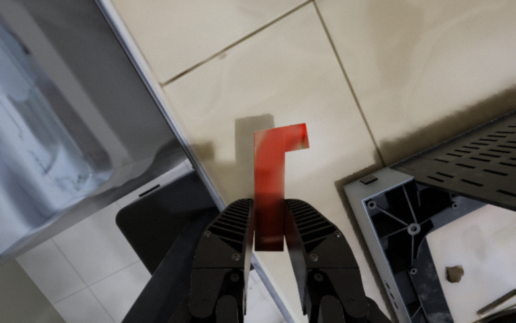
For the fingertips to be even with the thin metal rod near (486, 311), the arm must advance 4.2 centimeters.
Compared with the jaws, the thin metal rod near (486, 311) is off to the right.
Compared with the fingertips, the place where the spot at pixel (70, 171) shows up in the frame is higher.
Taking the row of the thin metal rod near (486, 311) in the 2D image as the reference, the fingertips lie above it.
